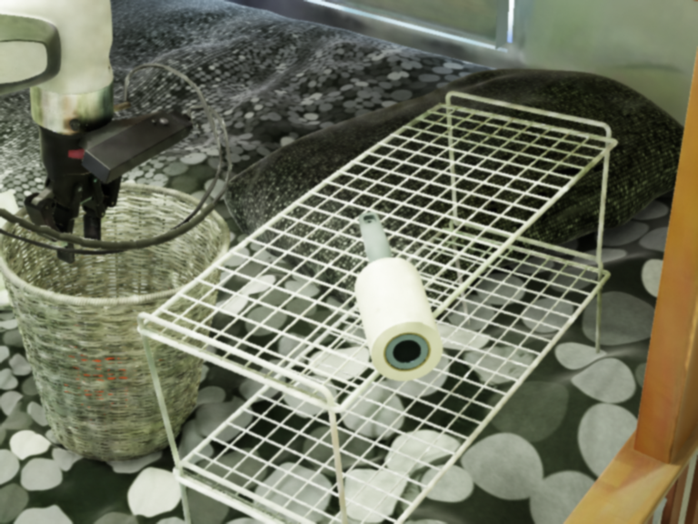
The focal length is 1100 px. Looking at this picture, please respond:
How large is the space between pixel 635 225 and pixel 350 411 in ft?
2.444

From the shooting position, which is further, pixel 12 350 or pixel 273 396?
pixel 12 350

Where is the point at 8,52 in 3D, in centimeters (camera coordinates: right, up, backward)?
(-33.2, 20.4, -107.3)

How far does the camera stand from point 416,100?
1.920 m

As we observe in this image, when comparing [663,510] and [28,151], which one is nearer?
[663,510]

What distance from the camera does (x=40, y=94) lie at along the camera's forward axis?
115.4 centimetres

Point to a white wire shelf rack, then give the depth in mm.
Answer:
(403,518), 1058 mm

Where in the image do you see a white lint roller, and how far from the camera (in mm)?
(415,337), 912 mm

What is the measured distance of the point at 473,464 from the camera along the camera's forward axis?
1.319 meters

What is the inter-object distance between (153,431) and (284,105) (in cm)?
93.6

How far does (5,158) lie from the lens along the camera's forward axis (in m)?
2.019

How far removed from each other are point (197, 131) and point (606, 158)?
99.8 centimetres

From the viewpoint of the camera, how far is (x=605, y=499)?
1.104m

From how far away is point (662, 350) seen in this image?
1075 millimetres

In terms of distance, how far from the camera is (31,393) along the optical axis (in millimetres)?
1494

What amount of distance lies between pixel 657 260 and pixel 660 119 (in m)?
0.338

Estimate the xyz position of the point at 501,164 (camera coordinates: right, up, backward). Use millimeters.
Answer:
(232, 149, -1677)

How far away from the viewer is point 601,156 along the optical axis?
1241mm

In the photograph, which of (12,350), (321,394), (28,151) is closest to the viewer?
(321,394)
